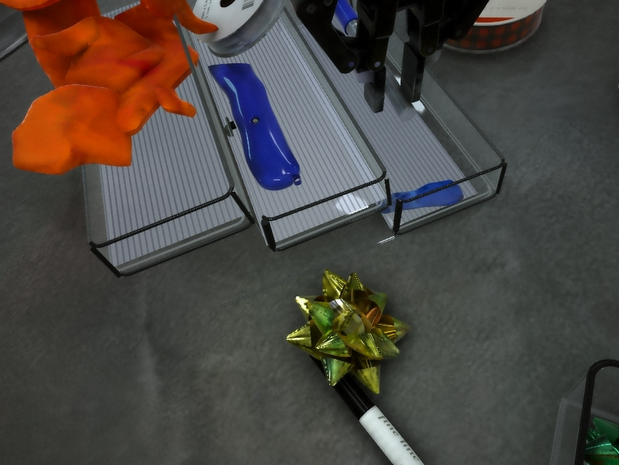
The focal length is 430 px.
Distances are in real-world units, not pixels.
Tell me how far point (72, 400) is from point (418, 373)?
0.210m

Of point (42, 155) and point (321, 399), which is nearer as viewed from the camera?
point (42, 155)

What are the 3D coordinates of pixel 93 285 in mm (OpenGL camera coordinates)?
(-154, -38, -308)

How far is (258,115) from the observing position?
288mm

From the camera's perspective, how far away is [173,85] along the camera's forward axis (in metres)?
0.265

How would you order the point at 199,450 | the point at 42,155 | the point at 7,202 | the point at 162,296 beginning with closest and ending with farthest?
the point at 42,155, the point at 199,450, the point at 162,296, the point at 7,202

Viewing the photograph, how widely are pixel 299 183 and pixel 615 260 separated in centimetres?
19.2

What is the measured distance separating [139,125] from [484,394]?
0.241m

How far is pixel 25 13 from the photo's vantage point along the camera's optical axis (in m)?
0.261

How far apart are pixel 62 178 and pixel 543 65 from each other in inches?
16.11

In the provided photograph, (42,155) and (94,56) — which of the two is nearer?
(42,155)

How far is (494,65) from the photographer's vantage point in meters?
0.358

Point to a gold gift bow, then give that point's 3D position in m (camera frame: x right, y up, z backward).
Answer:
(335,340), at (0.013, -0.054, -0.217)

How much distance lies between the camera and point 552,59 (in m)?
0.348

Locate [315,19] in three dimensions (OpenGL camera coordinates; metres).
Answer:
(0.003, 0.119, -0.242)

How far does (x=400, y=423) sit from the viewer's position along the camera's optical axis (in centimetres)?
23.2

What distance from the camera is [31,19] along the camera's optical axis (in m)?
0.261

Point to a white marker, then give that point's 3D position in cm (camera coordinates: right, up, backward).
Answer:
(382, 435), at (3.7, -10.2, -21.9)

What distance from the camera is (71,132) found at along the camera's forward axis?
0.733ft

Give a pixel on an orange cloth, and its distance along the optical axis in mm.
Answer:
(85,45), 252 mm
